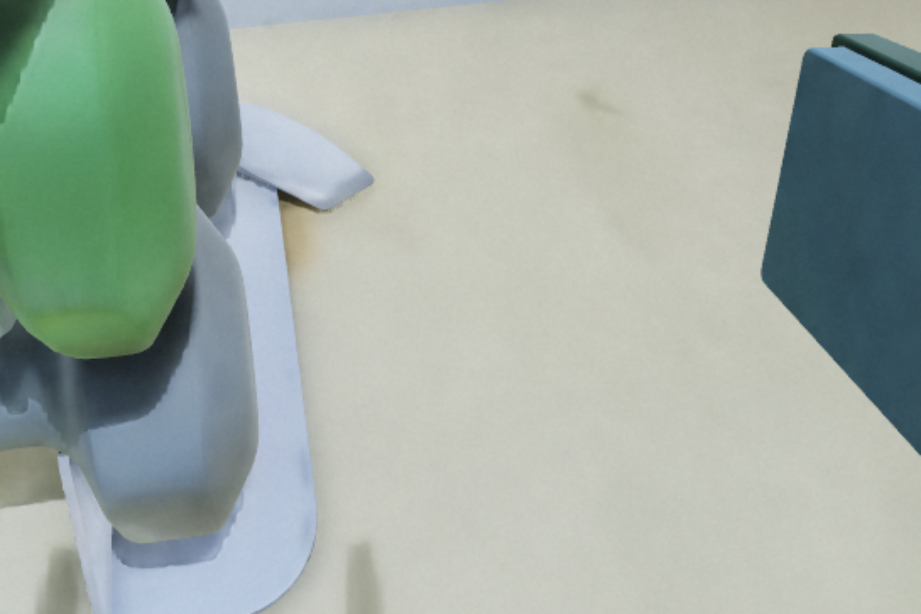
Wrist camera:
**Q: in the gripper frame, how should the end effector translate to align with the green dumbbell at [78, 237]? In cm, please. Digits only. Count right and up as positive.**
(-3.9, -3.5)

**how far r the fingers from the pale angular block at [271, 136]
In cm, please. Digits only.**
31.4

**Tell me if the tool tip is pointed at the spot at pixel [98, 10] with no more than 2 cm of miss. True or false?**
false

**The green dumbbell at [78, 237]: still ahead of the fingertips after they advance 7.5 cm in the direction they face? True or false?**
false

